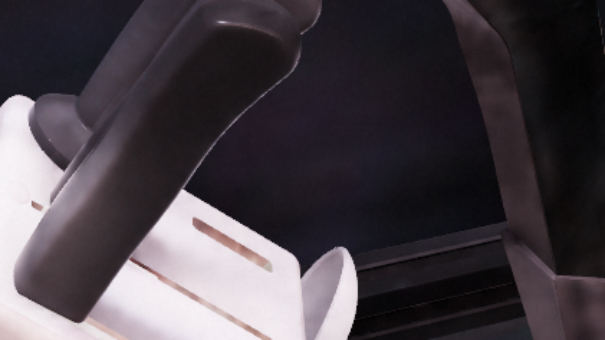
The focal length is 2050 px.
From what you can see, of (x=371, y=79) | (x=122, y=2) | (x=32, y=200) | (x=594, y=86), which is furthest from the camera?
(x=371, y=79)

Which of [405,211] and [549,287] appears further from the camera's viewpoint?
[405,211]

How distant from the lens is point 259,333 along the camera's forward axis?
1.165ft

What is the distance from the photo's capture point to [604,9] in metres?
0.557

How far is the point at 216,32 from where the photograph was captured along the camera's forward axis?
29.1 centimetres

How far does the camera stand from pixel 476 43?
0.215 meters

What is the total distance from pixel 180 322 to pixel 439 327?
21.7 centimetres

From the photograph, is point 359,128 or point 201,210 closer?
point 201,210

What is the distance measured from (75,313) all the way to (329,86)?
0.220 meters

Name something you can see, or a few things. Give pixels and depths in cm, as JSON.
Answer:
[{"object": "toy knife", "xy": [158, 164], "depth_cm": 30.1}]

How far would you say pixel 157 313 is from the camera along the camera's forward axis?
0.337 meters

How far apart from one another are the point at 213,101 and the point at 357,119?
0.791 ft

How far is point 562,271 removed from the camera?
21.4cm

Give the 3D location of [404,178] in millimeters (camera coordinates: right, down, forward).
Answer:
(28, 2, 554)

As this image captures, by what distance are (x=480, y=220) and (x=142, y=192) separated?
11.26 inches

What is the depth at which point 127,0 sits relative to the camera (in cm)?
48.7

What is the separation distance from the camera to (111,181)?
303 millimetres

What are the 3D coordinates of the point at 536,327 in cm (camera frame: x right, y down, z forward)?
(2.5, 1.7, 22.3)
